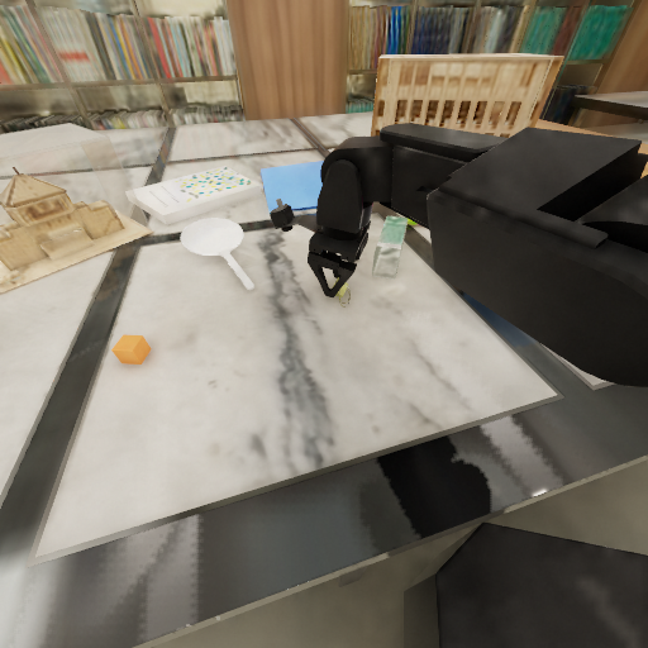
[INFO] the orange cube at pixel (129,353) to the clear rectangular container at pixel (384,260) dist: 0.388 metres
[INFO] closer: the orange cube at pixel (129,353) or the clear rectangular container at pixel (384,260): the orange cube
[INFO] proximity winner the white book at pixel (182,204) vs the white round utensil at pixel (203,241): the white round utensil
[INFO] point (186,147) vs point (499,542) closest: point (499,542)
